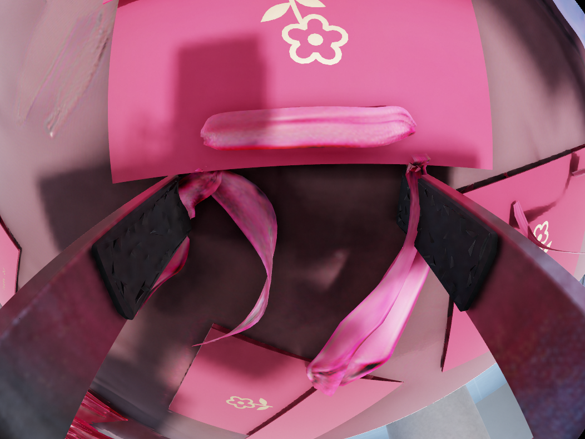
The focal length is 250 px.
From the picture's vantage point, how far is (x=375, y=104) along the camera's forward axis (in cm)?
7.0

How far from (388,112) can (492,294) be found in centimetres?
5.4

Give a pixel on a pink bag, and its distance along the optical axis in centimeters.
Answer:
(202,76), 6.6 centimeters

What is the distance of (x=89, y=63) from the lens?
2.71 inches

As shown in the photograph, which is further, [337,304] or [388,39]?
[337,304]

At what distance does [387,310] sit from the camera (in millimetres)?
94

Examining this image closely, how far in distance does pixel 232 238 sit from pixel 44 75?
0.430 ft

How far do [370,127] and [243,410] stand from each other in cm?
19.8

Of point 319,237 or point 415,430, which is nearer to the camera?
point 319,237

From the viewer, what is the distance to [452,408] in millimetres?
246

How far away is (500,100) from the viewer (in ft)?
0.250

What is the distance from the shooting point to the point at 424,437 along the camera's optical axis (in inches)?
8.98

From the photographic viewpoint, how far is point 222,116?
61 millimetres

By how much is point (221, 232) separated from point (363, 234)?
0.188 feet

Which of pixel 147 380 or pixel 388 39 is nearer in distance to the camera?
pixel 388 39

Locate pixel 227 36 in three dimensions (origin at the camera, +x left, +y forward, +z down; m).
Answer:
(0.020, 0.063, -0.058)

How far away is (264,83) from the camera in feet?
0.223

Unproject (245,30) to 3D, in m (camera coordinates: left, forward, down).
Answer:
(0.014, 0.063, -0.059)
